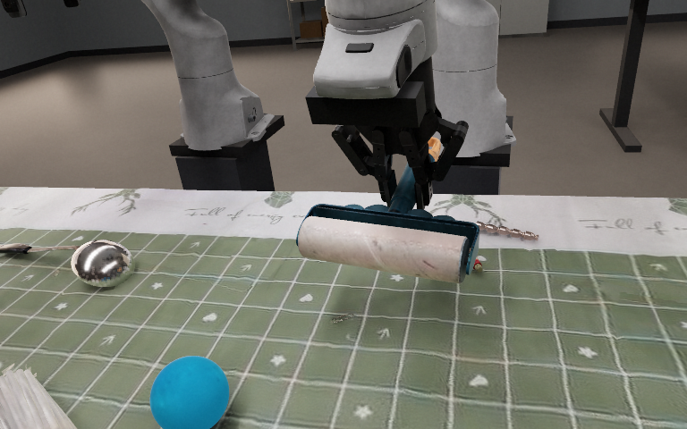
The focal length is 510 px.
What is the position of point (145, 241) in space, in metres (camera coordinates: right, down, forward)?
(-0.287, 0.039, 0.735)

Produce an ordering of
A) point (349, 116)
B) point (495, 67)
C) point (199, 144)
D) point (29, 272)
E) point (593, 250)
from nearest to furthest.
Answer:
1. point (349, 116)
2. point (593, 250)
3. point (29, 272)
4. point (495, 67)
5. point (199, 144)

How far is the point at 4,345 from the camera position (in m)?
0.555

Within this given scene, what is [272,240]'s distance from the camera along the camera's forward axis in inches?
27.66

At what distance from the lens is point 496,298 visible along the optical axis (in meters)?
0.549

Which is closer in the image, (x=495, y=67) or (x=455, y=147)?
(x=455, y=147)

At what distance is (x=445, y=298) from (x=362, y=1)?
32.2 centimetres

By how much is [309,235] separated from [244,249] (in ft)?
0.719

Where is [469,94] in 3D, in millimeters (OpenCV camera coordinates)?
(203, -195, 823)

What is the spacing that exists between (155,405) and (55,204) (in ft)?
2.046

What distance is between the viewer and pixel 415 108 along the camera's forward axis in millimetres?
376

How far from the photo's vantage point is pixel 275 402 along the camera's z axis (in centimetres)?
44.9

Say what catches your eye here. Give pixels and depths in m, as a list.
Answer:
- ladle (104,271): 0.626 m
- lint roller (352,228): 0.482 m

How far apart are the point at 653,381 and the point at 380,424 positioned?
23.5 centimetres

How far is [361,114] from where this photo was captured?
0.397 metres

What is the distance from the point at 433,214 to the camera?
726 mm

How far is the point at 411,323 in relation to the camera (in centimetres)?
52.1

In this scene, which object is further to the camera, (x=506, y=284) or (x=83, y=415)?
(x=506, y=284)
